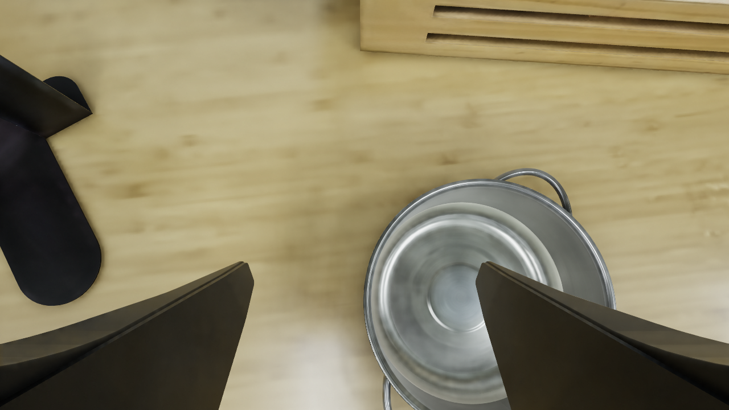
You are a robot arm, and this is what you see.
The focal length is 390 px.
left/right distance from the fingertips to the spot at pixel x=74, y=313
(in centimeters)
Left by 17.5 centimeters
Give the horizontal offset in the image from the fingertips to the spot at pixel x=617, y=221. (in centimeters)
Right by 16.2 centimeters
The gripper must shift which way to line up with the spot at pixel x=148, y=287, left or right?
Left
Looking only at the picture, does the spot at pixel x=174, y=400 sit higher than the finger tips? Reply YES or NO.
NO
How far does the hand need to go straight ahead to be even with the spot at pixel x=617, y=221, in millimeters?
Approximately 95 millimeters
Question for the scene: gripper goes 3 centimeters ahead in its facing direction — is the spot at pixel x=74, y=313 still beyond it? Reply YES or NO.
YES
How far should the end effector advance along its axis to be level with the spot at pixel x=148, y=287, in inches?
Approximately 2.3 inches
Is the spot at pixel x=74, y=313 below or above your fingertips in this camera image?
Below
